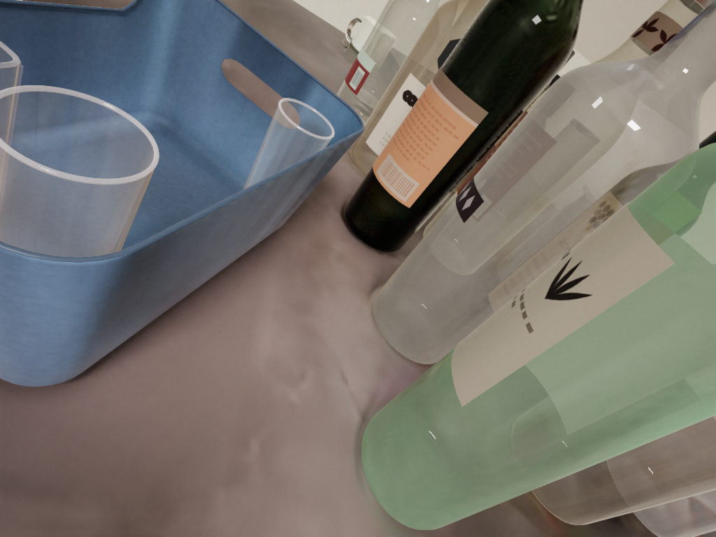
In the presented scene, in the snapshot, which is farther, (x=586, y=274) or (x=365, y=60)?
(x=365, y=60)

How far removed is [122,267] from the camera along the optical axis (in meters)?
0.115

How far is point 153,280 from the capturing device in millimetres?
150

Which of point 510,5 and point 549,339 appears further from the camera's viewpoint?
point 510,5

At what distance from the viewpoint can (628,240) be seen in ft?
0.442

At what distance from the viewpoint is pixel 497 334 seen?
17.1 centimetres

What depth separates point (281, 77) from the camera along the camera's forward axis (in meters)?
0.292

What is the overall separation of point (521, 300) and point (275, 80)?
230 mm

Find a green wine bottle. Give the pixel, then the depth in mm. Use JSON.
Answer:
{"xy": [521, 36], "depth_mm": 265}

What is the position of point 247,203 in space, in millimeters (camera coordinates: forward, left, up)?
(171, 46, 27)

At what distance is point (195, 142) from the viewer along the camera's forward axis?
327 mm

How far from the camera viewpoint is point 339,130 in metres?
0.293

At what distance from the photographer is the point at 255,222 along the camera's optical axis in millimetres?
217

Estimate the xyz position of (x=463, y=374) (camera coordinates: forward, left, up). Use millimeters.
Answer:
(179, -46, -46)

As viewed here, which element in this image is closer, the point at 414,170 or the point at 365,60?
the point at 414,170

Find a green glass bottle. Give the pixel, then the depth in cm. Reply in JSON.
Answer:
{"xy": [552, 414], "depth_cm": 15.0}

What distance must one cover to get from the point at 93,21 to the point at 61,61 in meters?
0.030

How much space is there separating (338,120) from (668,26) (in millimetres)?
254

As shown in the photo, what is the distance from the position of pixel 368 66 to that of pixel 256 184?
39.8cm
